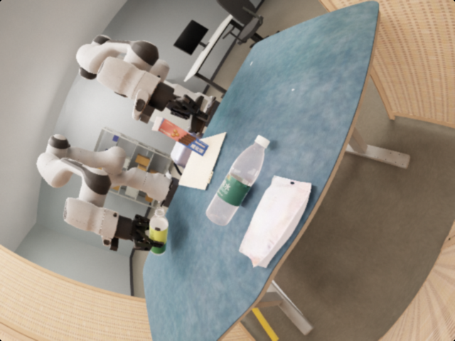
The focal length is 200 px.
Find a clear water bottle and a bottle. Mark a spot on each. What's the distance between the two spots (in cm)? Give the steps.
Clear water bottle: at (246, 177), depth ≈ 41.3 cm
Bottle: at (161, 228), depth ≈ 56.0 cm
Difference in the image plane ≈ 29.5 cm
Depth difference = 56.0 - 41.3 = 14.7 cm
Total distance = √(difference in the image plane² + depth difference²) = √(29.5² + 14.7²) = 33.0 cm
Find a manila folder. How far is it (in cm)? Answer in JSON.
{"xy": [195, 178], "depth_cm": 74.9}
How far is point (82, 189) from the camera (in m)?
0.50
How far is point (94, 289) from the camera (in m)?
0.79
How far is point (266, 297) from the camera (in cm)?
90.7
